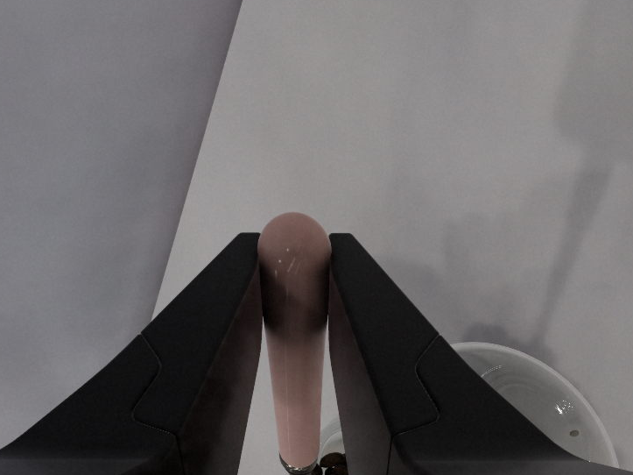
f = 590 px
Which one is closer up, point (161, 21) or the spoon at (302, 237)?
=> the spoon at (302, 237)
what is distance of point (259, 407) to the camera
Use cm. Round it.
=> 43 centimetres
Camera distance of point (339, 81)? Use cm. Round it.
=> 27 centimetres
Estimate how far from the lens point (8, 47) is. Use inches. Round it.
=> 11 inches
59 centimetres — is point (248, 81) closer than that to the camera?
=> yes
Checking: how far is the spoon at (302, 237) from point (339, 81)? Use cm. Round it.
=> 19 centimetres
